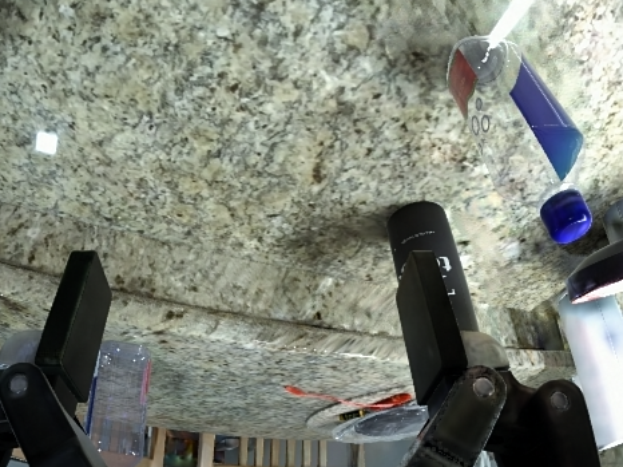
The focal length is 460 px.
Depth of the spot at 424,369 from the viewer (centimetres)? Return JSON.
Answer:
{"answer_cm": 10.9}
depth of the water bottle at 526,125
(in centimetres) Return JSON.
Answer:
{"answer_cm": 26.1}
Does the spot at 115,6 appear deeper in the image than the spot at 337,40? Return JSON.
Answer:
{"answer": false}
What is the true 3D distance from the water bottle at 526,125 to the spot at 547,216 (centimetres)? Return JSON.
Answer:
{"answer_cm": 5.8}
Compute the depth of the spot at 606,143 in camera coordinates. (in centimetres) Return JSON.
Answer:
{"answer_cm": 44.5}
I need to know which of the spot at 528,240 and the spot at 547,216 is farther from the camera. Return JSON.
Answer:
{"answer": "spot at 528,240"}
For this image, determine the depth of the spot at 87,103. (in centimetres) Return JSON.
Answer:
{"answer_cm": 35.2}
